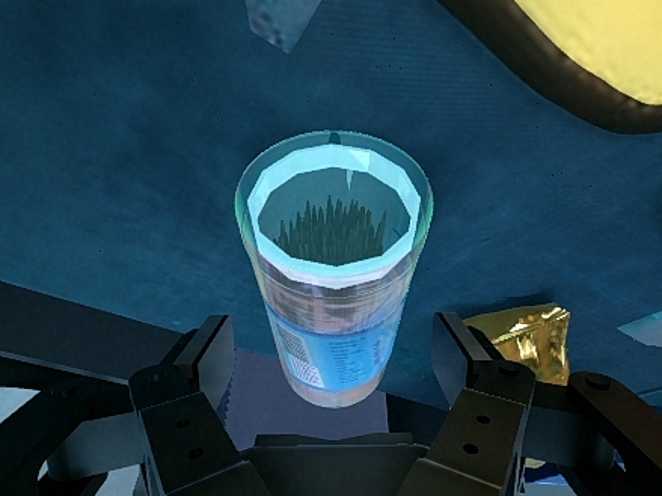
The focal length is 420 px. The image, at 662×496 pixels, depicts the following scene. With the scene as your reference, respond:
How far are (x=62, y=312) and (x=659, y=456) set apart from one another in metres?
0.33

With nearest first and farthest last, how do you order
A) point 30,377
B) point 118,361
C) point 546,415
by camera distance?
point 546,415
point 30,377
point 118,361

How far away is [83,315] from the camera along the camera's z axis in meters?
0.31

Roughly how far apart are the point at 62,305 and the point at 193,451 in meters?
0.28

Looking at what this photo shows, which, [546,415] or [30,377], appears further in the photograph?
[30,377]

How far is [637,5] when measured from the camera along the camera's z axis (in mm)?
99

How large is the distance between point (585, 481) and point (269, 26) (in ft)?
0.43

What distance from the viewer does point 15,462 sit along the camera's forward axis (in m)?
0.08

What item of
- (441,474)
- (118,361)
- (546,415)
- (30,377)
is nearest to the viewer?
(441,474)

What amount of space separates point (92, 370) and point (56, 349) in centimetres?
2.7

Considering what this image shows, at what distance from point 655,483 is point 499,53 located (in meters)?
0.10

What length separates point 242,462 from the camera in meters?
0.07

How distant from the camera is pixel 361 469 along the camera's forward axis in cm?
7.4

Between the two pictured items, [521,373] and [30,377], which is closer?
[521,373]

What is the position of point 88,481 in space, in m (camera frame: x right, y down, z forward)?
(-0.055, 0.053, 0.096)

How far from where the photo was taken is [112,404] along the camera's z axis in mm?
100

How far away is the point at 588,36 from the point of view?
10.5 cm

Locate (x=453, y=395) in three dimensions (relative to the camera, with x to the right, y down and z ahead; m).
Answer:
(0.036, 0.044, 0.124)

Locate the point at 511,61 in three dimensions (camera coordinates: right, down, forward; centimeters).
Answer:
(4.9, -5.0, 11.1)

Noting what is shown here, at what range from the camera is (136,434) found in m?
0.10

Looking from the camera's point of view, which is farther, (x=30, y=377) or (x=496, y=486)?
(x=30, y=377)

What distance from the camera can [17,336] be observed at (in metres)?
0.27

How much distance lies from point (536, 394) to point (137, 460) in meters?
0.10
